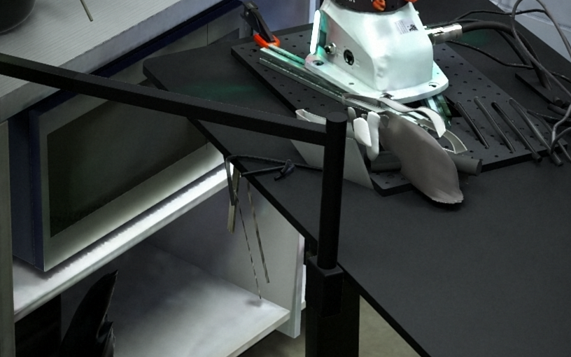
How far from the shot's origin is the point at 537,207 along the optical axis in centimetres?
321.0

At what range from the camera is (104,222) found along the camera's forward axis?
12.858ft

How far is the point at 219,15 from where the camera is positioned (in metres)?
3.992

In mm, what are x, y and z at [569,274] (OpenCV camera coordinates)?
(372, 125, 3070)

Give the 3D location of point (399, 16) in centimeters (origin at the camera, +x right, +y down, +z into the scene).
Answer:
(16.4, -23.3, 337.7)

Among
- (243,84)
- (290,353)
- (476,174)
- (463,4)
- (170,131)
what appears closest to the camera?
(476,174)

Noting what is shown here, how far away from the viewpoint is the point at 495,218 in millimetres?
3180

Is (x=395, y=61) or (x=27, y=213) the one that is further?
(x=27, y=213)

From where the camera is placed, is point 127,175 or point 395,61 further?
point 127,175

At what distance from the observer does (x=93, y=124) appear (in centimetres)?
380.2

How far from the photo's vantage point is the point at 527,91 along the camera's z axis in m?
3.493

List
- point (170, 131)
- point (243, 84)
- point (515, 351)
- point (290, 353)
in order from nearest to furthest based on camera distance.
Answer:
point (515, 351) < point (243, 84) < point (170, 131) < point (290, 353)

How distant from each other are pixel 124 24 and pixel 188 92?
1.048ft

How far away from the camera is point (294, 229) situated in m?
4.396

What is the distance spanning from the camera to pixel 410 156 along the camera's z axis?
3.210 m

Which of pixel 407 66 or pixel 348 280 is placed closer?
pixel 348 280

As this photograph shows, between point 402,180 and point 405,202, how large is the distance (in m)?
0.043

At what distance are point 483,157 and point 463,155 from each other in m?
0.087

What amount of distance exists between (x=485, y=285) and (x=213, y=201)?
152.3 cm

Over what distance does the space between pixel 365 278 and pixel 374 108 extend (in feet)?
1.160

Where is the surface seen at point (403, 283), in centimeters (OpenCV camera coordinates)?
(15.2, 13.5, 303.4)

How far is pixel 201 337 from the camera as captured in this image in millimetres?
4409

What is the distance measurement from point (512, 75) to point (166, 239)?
1.273 metres
